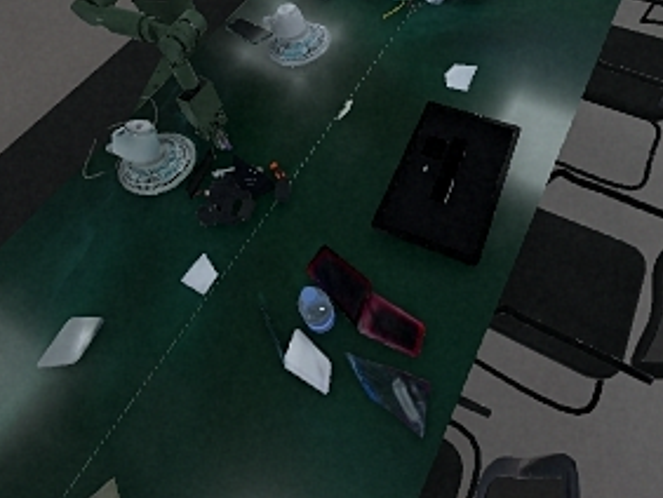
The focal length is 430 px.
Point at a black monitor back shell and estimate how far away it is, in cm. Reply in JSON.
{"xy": [436, 196], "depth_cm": 114.6}
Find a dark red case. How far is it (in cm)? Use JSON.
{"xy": [382, 320], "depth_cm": 100.1}
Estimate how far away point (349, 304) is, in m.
1.03
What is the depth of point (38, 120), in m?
2.45
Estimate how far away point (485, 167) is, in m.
1.20
